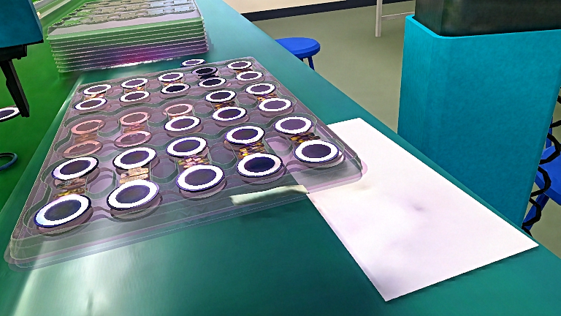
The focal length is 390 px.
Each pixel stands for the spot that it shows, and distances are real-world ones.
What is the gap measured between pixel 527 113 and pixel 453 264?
0.850 ft

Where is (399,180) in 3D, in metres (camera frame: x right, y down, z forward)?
(0.108, 0.020, 0.356)

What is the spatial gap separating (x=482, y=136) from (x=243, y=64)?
385 mm

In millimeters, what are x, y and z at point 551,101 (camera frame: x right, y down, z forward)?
(293, -61, 425)

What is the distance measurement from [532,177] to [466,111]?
13.1 cm

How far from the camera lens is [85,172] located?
377 mm

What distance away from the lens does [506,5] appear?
38.7 cm

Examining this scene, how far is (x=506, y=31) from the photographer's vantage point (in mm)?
399

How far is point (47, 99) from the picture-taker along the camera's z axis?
0.693 m

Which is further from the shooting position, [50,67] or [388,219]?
[50,67]

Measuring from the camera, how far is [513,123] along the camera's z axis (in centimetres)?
43.9

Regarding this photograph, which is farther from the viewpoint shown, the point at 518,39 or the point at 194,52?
the point at 194,52

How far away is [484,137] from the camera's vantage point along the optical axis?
0.448m

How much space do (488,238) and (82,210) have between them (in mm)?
315

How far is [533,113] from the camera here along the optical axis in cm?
43.2

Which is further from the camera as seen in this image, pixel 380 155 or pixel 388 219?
pixel 380 155

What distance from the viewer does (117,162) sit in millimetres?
388
